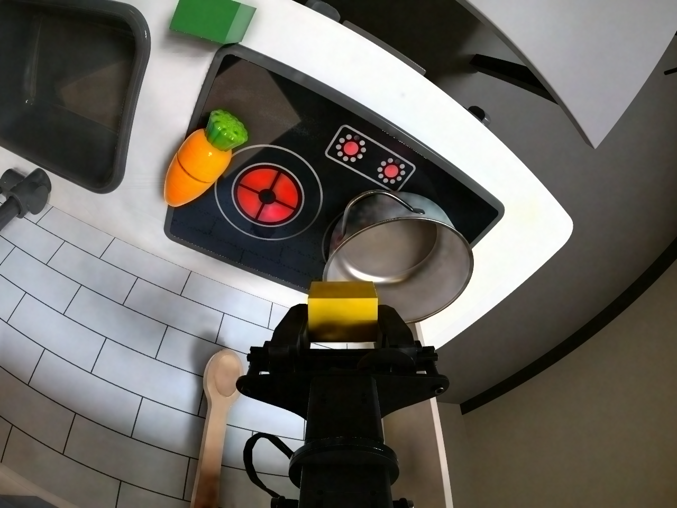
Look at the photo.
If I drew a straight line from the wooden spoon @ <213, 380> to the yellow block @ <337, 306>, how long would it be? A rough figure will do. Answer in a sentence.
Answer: From the wooden spoon @ <213, 380> to the yellow block @ <337, 306> it is 13cm.
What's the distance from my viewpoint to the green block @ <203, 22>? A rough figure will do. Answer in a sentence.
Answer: Seen from the camera, the green block @ <203, 22> lies at a depth of 12cm.
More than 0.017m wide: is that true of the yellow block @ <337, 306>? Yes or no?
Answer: Yes.
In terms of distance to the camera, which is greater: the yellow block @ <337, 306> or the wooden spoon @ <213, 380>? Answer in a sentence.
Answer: As for the yellow block @ <337, 306> and the wooden spoon @ <213, 380>, the farther away is the wooden spoon.
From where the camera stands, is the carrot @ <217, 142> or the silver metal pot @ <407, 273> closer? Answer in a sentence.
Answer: In this photo, of the carrot @ <217, 142> and the silver metal pot @ <407, 273>, the one closer to the camera is the carrot.
